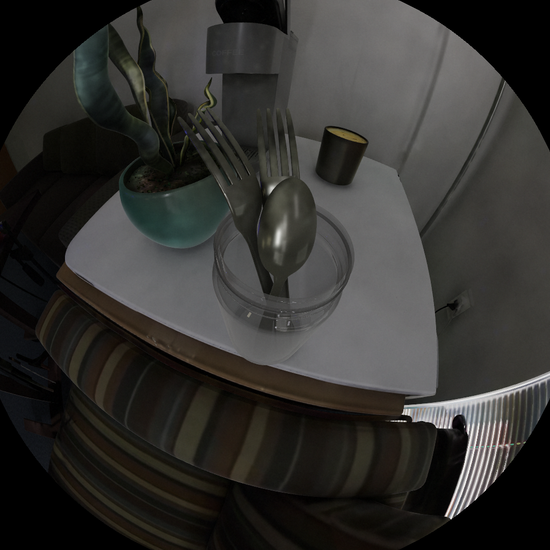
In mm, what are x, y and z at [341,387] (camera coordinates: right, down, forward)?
(78, 132, 210)

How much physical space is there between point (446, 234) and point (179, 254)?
38.78 inches

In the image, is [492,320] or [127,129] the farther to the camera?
[492,320]

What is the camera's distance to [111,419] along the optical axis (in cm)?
27.3

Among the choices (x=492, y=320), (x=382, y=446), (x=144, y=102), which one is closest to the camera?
(x=144, y=102)

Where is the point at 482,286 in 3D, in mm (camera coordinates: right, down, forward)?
(665, 37, 429)

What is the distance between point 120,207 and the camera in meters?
0.287

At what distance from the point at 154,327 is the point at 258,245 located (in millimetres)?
201

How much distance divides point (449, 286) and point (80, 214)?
1197mm

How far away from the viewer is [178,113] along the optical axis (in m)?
0.562

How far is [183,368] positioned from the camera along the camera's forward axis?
22.5 cm

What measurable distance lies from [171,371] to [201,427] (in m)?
0.081

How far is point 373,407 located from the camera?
19.6 centimetres

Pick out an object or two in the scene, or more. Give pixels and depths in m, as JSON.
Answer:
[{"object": "green plant", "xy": [176, 187], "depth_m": 0.179}, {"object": "floor lamp", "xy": [423, 231], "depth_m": 0.493}, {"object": "silver spoon", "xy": [289, 238], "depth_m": 0.106}, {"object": "dark cylindrical container", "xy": [342, 164], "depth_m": 0.333}, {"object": "silver fork", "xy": [250, 191], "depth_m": 0.096}]

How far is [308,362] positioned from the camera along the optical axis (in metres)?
0.194

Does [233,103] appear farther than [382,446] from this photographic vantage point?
Yes

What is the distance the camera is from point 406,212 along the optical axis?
0.371m

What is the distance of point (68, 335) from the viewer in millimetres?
202
